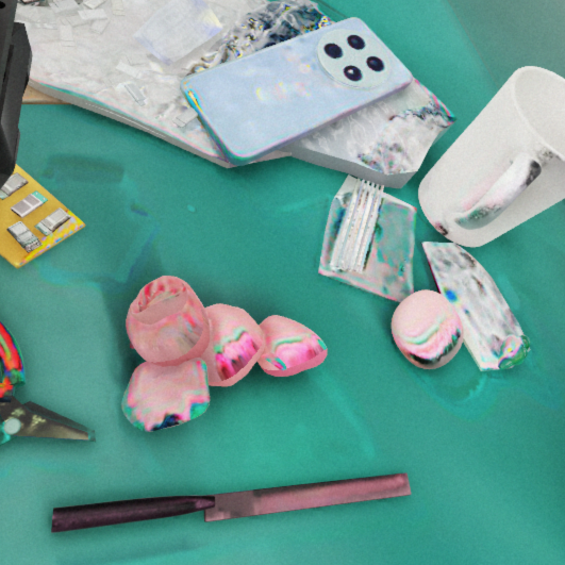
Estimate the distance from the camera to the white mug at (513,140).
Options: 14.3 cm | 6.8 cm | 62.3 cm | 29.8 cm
29.8 cm
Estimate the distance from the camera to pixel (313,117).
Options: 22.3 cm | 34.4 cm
34.4 cm
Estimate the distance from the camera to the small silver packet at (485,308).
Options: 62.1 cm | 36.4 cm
36.4 cm
